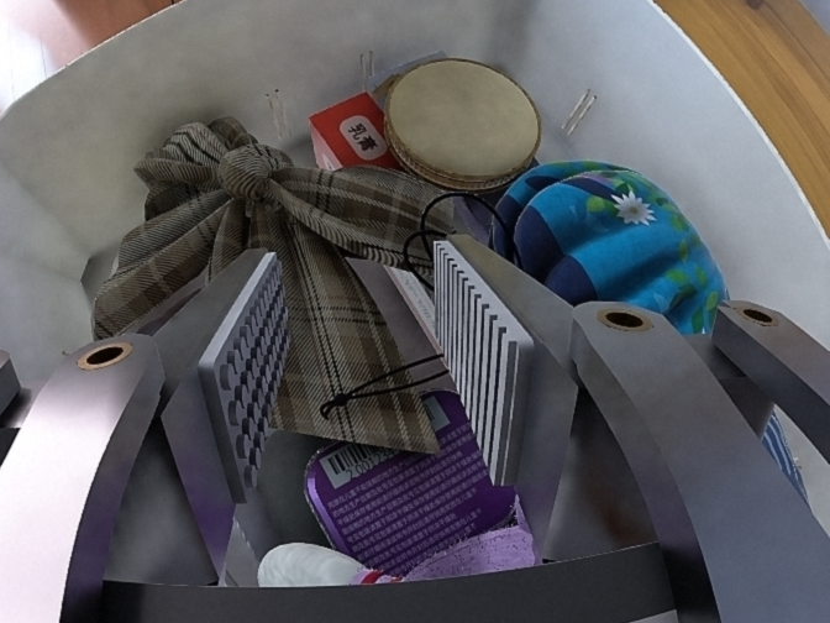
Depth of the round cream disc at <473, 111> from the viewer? ~5.3 inches
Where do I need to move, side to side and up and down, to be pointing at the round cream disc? 1.5 inches to the right, 1.7 inches up
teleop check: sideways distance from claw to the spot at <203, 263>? 1.9 inches to the left
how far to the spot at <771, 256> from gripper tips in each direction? 5.6 inches to the right, 0.5 inches up, 0.9 inches forward
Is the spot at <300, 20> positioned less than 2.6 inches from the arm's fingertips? No
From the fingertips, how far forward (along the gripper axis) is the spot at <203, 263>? ~1.7 inches
